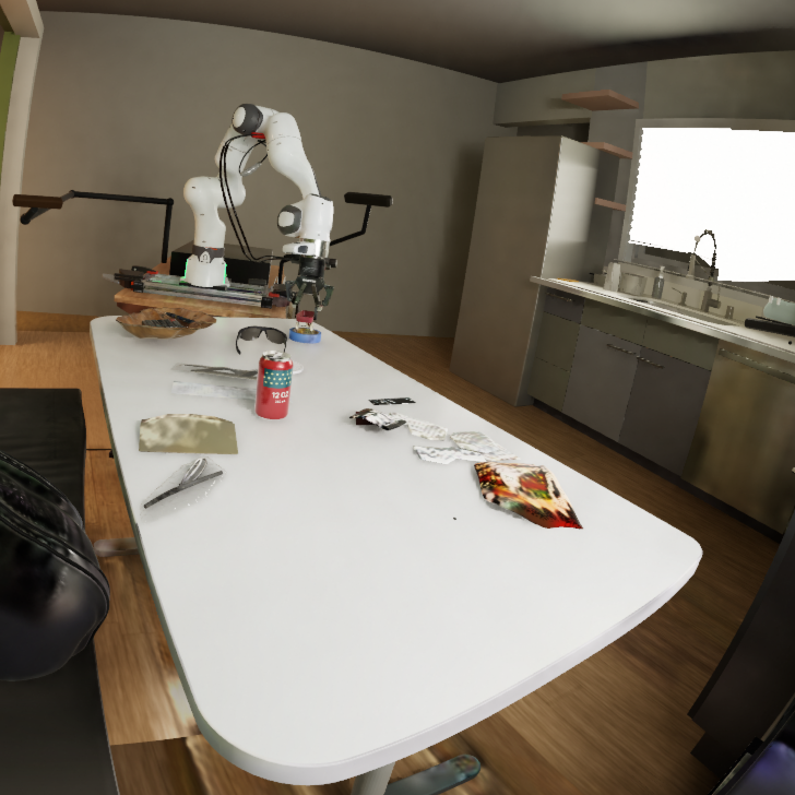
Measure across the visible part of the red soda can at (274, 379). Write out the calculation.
Real size ≈ 13.3 cm
Opposite edges: (270, 420), (277, 350)
Apparent size = √((277 - 270)² + (420 - 350)²) = 70 px
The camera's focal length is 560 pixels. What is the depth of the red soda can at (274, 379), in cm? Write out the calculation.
Depth = focal length × real size / apparent size = 560 × 13.3 / 70 = 106.4 cm
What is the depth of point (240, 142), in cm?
178.5
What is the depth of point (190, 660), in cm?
43.8
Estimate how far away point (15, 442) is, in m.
1.141
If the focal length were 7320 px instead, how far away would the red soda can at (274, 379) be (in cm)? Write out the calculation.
Depth = focal length × real size / apparent size = 7320 × 13.3 / 70 = 1390.8 cm
